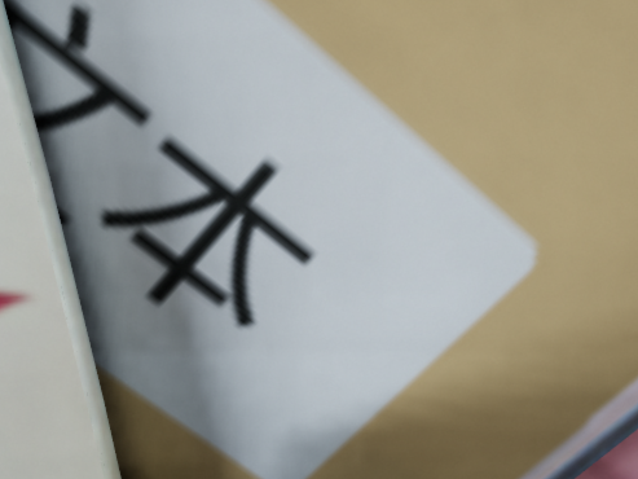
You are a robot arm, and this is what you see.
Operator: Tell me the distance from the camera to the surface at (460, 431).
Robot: Roughly 0.109 meters
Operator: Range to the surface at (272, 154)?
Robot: Roughly 0.094 meters
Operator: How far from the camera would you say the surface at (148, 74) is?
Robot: Roughly 0.089 meters
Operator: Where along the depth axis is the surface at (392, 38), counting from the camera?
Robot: Roughly 0.089 meters
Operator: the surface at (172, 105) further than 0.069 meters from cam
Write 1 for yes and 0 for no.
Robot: 1
